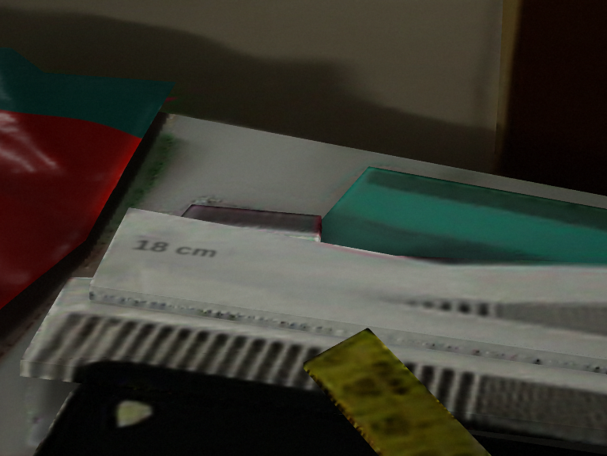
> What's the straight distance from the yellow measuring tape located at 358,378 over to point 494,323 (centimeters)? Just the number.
7.1
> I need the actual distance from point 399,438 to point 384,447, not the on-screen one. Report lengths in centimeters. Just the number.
0.4
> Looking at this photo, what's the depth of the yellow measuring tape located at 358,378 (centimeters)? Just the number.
27.2
